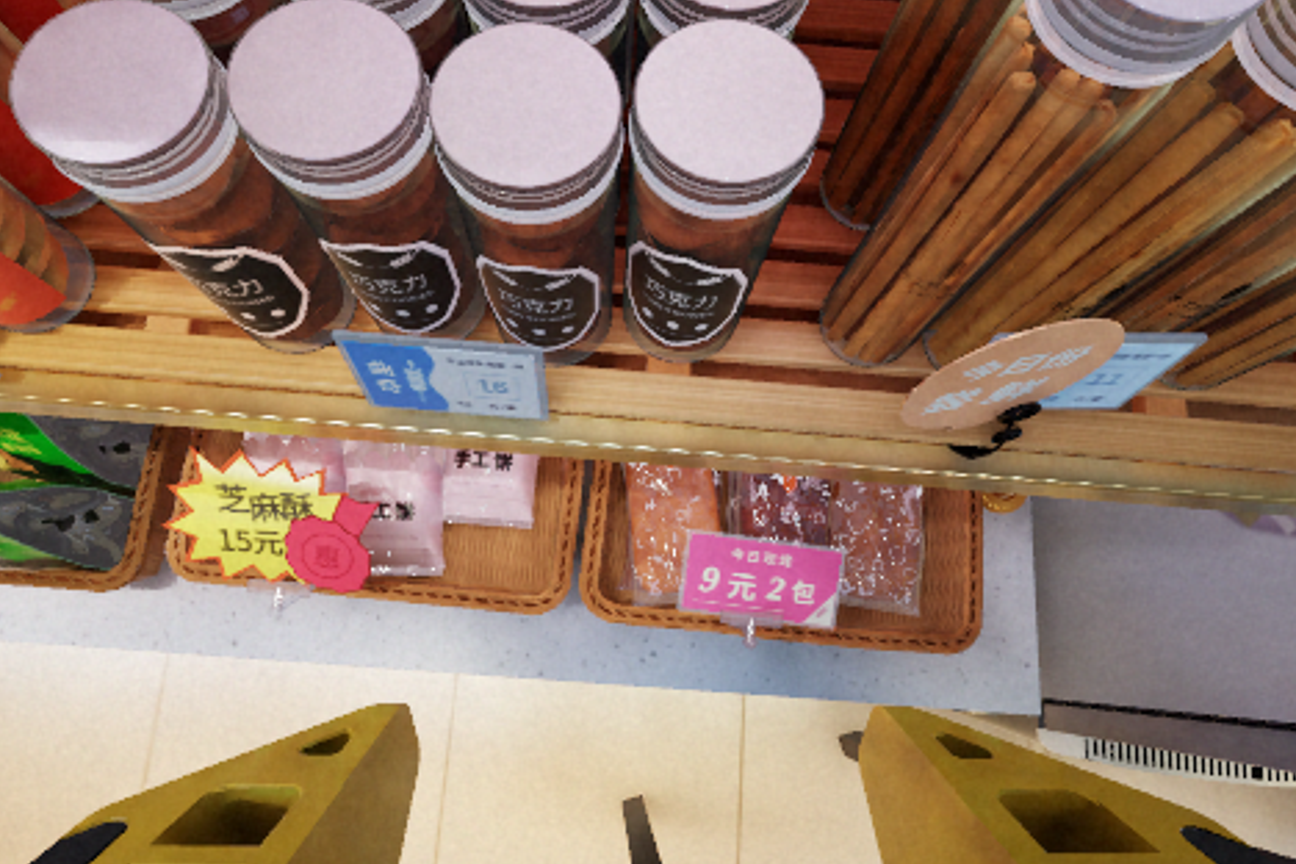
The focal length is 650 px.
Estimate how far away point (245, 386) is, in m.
0.37
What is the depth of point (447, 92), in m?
0.22
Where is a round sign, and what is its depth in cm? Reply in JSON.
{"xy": [948, 402], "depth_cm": 30.9}
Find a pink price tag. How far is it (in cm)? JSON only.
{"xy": [746, 588], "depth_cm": 59.0}
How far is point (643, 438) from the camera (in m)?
0.37
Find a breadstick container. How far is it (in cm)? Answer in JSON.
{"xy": [965, 209], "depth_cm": 23.5}
